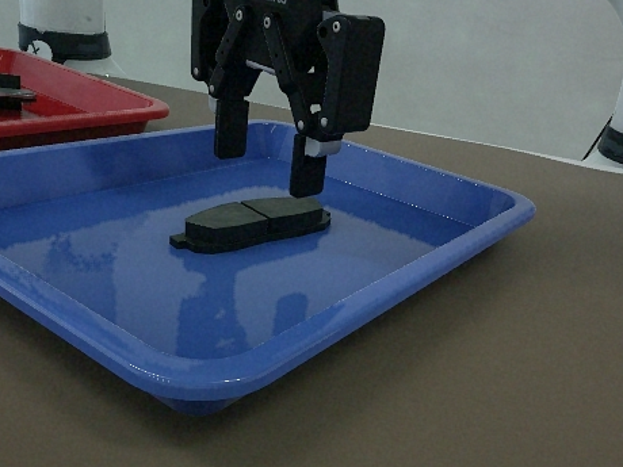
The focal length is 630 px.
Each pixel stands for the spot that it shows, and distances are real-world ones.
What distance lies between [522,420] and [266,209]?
0.205 m

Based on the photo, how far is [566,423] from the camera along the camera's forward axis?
256mm

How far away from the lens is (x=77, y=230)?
369 millimetres

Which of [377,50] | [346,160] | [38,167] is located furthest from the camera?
[346,160]

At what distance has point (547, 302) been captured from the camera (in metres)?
0.361

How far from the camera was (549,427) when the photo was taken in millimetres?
253

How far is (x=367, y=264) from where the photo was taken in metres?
0.374

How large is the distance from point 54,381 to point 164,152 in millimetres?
252

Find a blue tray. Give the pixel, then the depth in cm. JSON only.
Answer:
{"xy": [187, 321], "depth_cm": 29.1}

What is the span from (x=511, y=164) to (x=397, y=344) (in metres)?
0.410

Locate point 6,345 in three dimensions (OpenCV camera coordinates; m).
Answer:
(-0.126, 0.047, 0.268)

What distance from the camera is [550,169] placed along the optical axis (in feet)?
2.162

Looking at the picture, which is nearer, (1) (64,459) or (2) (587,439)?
(1) (64,459)

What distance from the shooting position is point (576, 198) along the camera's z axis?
1.880 ft

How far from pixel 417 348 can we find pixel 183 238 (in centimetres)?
14.8

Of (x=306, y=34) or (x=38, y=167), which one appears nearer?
(x=306, y=34)

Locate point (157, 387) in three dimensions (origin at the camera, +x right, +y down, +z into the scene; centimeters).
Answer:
(-4.9, 4.9, 20.3)

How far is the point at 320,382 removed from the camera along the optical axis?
10.60 inches
